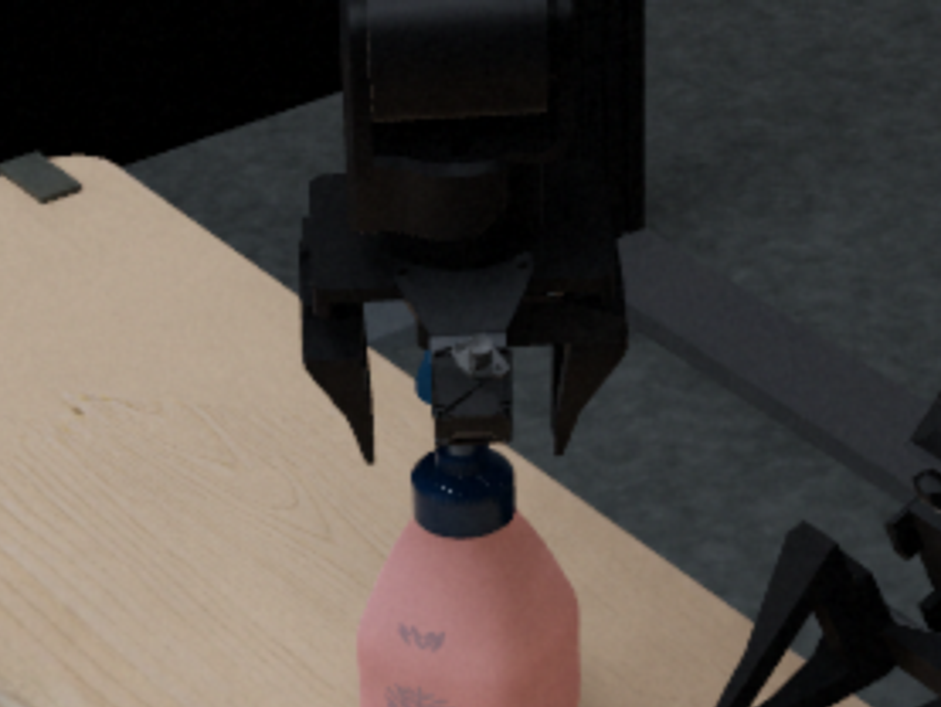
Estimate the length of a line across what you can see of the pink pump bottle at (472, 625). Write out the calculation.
True size ~ 8.3 cm
Endpoints: (357, 625), (580, 625)
Apparent size = 580 - 357 = 223 px
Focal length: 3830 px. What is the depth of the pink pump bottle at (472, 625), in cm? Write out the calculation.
Depth = focal length * true size / apparent size = 3830 * 8.3 / 223 = 142.6 cm
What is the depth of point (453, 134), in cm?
126.3
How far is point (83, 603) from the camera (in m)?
1.560
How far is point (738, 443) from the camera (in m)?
2.722
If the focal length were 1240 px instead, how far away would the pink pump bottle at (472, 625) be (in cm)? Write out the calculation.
Depth = focal length * true size / apparent size = 1240 * 8.3 / 223 = 46.2 cm
